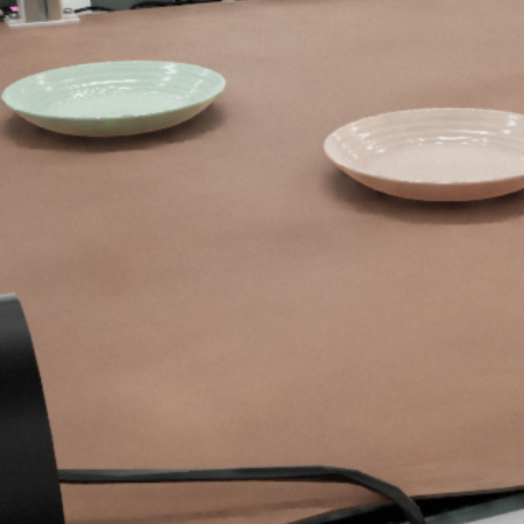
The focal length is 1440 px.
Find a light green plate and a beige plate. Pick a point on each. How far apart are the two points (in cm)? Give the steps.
Light green plate: at (70, 92), depth ≈ 136.0 cm
Beige plate: at (452, 155), depth ≈ 118.8 cm
Offset in the image plane ≈ 36.7 cm
Depth offset = 136.0 - 118.8 = 17.2 cm
Distance = √(offset in the image plane² + depth offset²) = √(36.7² + 17.2²) = 40.5 cm
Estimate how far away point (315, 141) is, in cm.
123.9
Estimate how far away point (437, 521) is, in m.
0.73
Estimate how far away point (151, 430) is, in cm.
75.5
